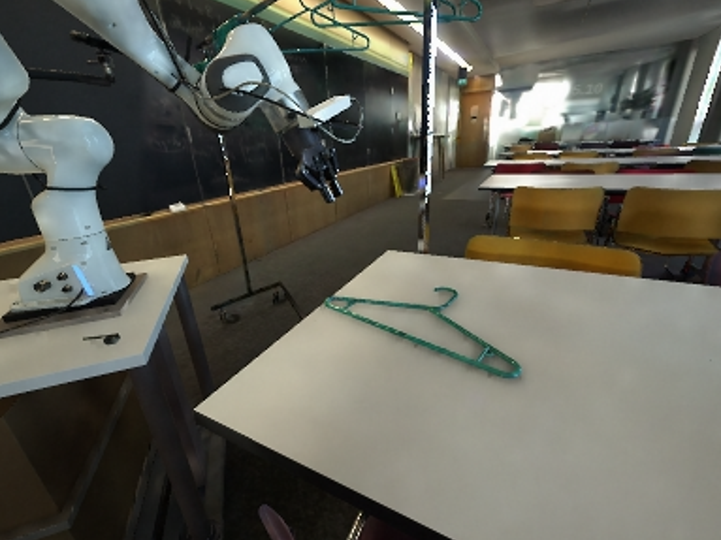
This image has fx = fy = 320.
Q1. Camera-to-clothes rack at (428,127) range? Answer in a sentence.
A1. Its depth is about 87.2 cm.

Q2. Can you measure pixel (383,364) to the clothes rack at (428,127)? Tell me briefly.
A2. Estimated: 66.7 cm.

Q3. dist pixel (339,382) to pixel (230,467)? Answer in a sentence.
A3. I'd say 96.9 cm.

